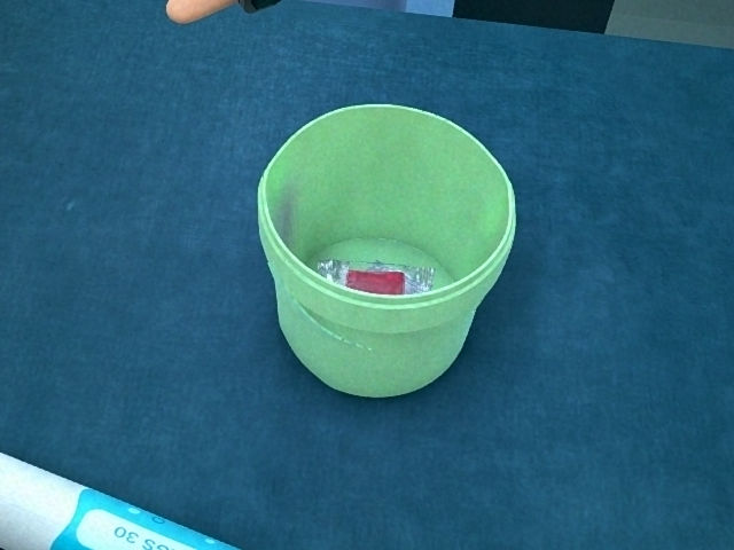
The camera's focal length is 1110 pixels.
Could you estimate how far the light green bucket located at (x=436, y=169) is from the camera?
67.8 cm.
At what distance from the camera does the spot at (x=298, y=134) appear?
It's 63.5 cm away.
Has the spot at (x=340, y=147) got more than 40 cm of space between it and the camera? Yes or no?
yes
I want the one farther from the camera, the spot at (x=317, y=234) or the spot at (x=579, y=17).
The spot at (x=579, y=17) is further away.
